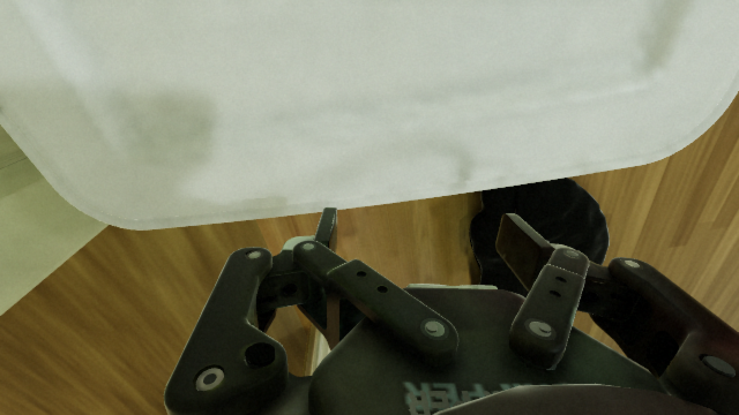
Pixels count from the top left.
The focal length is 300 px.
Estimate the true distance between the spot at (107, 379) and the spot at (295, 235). The direct distance between the spot at (107, 379) and the spot at (295, 235) works out to 114.2 centimetres.
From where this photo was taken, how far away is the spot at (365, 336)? Seen from the camera, the spot at (365, 336) lies at a depth of 7.8 centimetres.
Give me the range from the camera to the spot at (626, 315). The range from the camera to the spot at (626, 315) is 11.2 centimetres.
